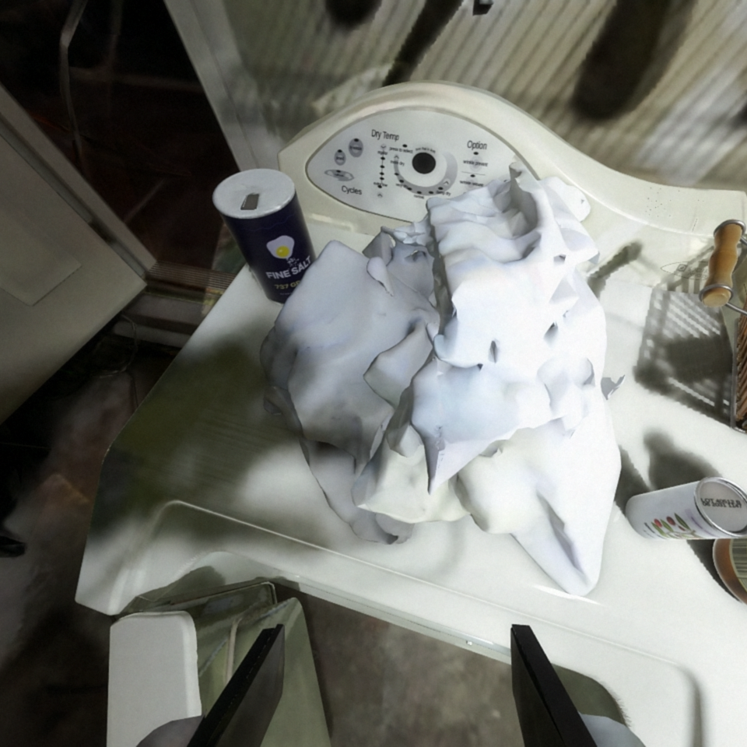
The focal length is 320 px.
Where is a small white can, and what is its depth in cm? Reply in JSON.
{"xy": [675, 514], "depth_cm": 25.3}
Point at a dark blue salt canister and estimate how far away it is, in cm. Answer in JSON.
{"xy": [249, 205], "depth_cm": 32.5}
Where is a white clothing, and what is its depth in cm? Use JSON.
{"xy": [548, 454], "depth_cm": 26.4}
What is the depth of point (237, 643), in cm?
41.4
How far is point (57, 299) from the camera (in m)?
1.163
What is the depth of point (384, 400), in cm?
33.2
